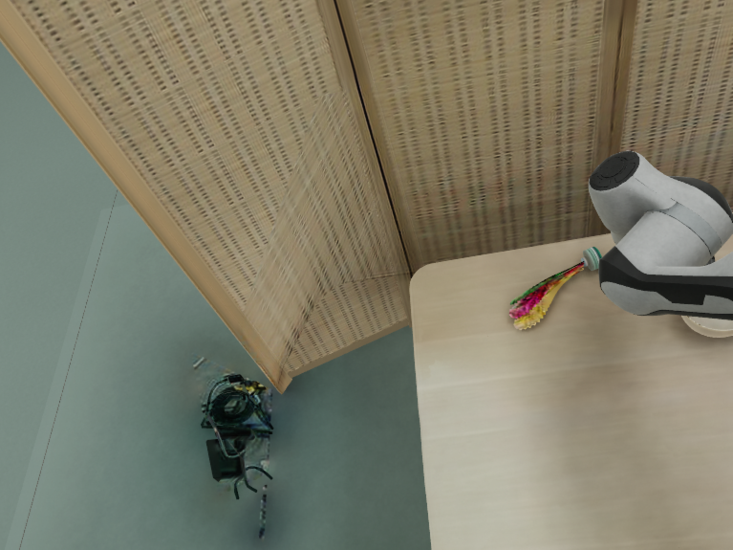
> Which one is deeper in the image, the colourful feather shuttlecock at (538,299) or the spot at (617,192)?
colourful feather shuttlecock at (538,299)
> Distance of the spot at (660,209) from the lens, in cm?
83.0
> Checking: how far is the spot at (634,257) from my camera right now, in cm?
81.5
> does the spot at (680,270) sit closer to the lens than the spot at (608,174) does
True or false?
true
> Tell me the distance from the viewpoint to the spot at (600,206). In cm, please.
89.1
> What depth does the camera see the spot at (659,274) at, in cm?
76.7
